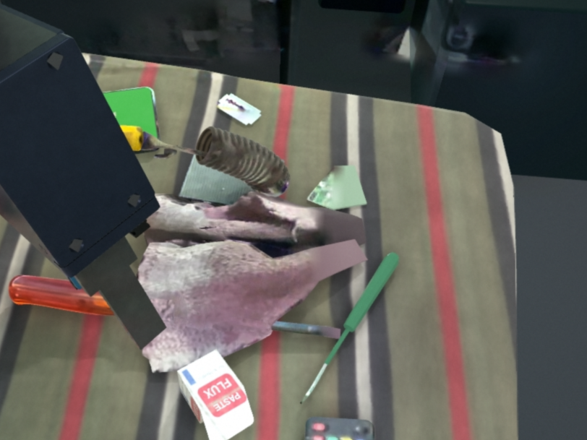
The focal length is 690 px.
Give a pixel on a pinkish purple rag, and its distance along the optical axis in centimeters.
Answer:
(219, 251), 53.0 centimeters

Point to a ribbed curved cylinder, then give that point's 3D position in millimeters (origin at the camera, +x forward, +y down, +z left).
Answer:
[246, 166], at (545, -42, 37)

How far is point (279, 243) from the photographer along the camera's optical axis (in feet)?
1.828

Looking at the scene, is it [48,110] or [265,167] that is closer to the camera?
[48,110]

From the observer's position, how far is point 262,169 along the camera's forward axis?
1.807 feet

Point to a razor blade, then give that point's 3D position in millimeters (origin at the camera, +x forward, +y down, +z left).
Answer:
(228, 105), at (652, -109, 61)

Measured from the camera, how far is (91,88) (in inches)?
8.51

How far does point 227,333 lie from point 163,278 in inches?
2.47

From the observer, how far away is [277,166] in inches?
21.90

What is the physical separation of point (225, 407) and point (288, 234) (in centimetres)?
15.6

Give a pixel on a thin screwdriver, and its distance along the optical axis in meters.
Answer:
(366,295), 0.532 meters

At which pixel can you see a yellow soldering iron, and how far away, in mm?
(136,144), 508 mm

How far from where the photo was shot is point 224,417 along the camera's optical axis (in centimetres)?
45.2

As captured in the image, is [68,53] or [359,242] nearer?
[68,53]

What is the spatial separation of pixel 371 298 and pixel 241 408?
137 millimetres

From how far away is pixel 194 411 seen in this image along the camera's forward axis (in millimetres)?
480

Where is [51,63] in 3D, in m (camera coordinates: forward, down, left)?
(0.204, -0.047, 0.072)

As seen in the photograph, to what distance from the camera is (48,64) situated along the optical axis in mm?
203

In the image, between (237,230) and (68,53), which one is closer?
(68,53)

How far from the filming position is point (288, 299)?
52.0cm

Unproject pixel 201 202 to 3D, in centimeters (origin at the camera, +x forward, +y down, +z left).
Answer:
(58.2, -1.5, 7.8)

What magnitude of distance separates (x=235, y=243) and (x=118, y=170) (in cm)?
30.7
